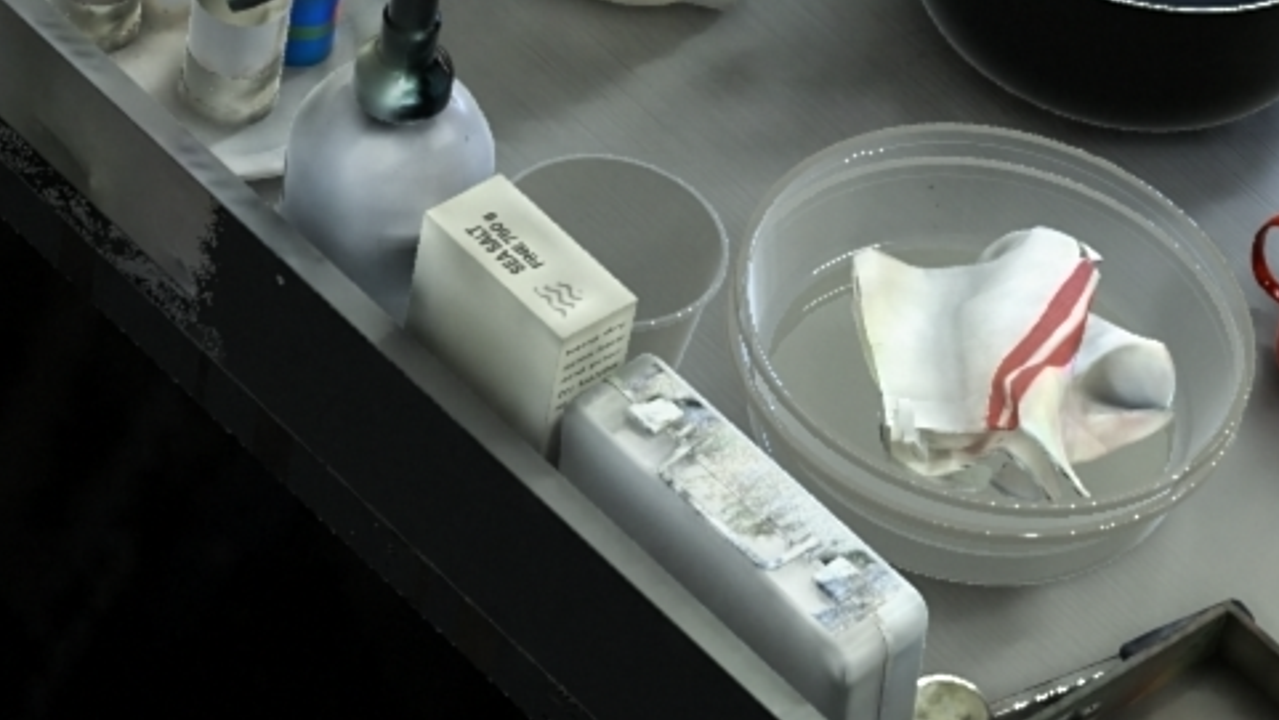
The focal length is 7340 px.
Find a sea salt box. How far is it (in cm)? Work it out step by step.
Location: (490, 290)
Edges: (423, 226), (597, 384)
Size in pixels = √((597 - 423)² + (384 - 226)²) = 235 px
True size ≈ 11.1 cm
Distance from the camera = focal length × true size / size in pixels = 7340 × 11.1 / 235 = 346.7 cm
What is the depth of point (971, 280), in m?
3.66
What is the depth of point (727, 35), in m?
3.81
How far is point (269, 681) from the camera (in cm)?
398.8
